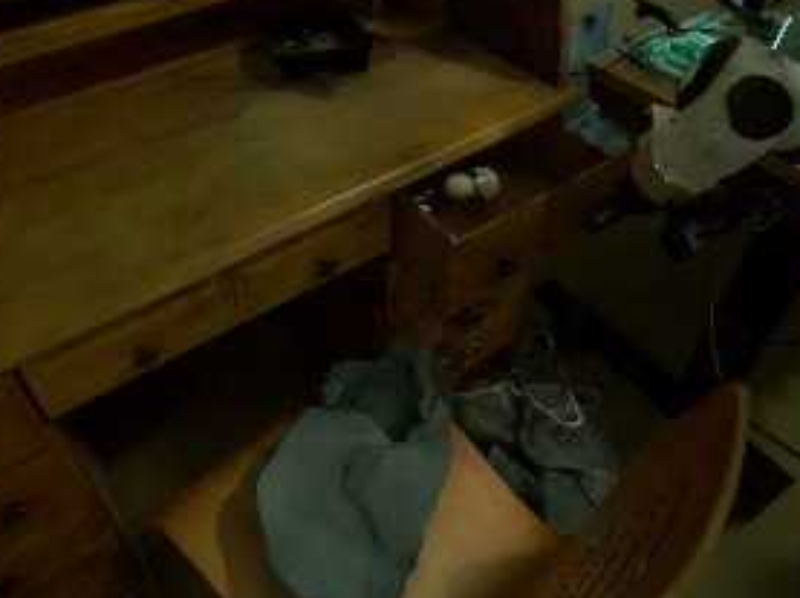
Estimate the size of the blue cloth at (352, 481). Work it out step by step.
Physical span: about 36.9 cm
Opposite edges: (295, 597), (420, 346)
Span in pixels = sqrt((420 - 295)^2 + (597 - 346)^2) = 280 px
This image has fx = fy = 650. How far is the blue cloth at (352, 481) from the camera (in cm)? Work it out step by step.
Distance = focal length * physical span / span in pixels = 650 * 36.9 / 280 = 85.7 cm
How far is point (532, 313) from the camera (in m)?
1.70
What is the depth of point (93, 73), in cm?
112.1
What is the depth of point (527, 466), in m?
1.30
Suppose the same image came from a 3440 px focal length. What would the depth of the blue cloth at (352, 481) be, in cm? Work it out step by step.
Distance = focal length * physical span / span in pixels = 3440 * 36.9 / 280 = 453.3 cm
